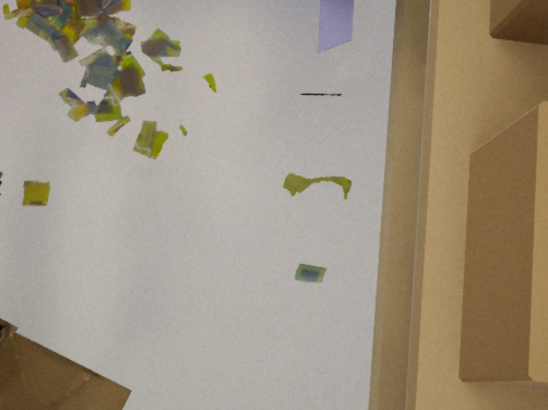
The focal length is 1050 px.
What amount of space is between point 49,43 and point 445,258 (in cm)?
96.9

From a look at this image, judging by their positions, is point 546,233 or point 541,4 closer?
point 546,233

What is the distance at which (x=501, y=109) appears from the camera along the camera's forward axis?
2.589 feet

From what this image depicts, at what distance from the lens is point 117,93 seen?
61.71 inches

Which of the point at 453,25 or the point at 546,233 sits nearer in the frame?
the point at 546,233

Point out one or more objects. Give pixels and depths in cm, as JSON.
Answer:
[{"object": "lavender sheet", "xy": [343, 2], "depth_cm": 163.4}, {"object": "brown cardboard box", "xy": [44, 399], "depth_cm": 142.5}]

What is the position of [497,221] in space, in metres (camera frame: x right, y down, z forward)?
(0.149, 0.011, 0.700)

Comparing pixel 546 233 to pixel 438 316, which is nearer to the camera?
pixel 546 233

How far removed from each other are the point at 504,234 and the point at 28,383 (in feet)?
2.98

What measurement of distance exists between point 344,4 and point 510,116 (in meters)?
0.88

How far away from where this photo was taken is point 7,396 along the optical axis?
4.631ft

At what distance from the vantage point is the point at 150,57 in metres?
1.58

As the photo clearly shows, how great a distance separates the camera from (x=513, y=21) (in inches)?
29.93

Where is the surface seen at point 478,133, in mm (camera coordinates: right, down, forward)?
(153, -54, 784)

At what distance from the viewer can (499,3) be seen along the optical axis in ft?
2.56

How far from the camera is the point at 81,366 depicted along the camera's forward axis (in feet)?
4.74

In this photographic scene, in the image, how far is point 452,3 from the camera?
2.622 ft

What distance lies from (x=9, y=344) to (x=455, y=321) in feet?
2.71
